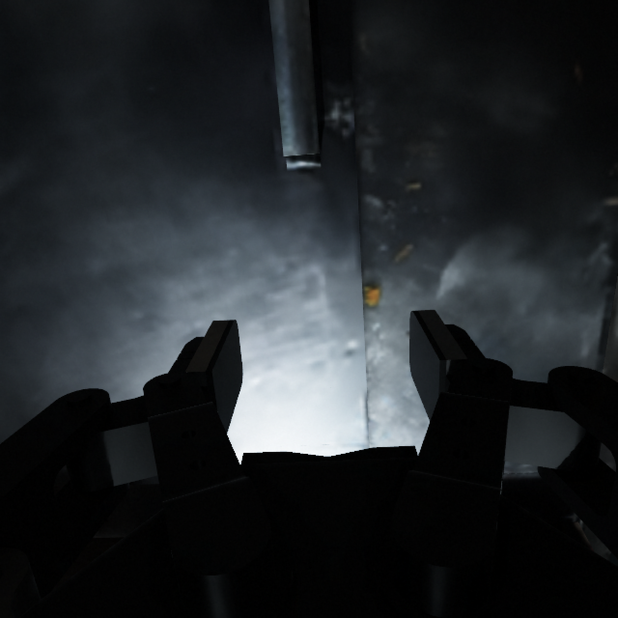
**Question:** How long would a straight line from the surface at (599, 139) to the surface at (244, 533) be in inches?
**Answer:** about 12 in

**Question:** From the camera's point of view, is the surface at (440, 58) more than 4 in away? Reply YES or NO.
**Answer:** YES

**Question:** If you measured from the camera, how much farther would the surface at (282, 285) be than the surface at (244, 533) in inches?
**Answer:** about 10 in

**Question:** Let me know whether the surface at (599, 139) is farther from the camera than 30 in. Reply YES or NO.
**Answer:** NO

